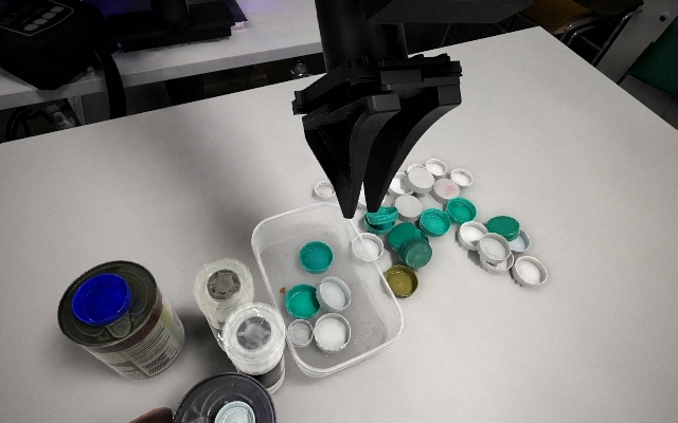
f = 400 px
depth of the blue cap at pixel 94,308
No need to be exact.
32 cm
From where this photo was taken, how far away is the tin can at pixel 129,352? No need to be exact.
33 cm
Who's closer to the camera, the surface at 111,322 or the green cap at pixel 392,216?
the surface at 111,322
Give me the direct distance from the blue cap at pixel 94,308 to the surface at 334,71. No need to be exact.
27 cm
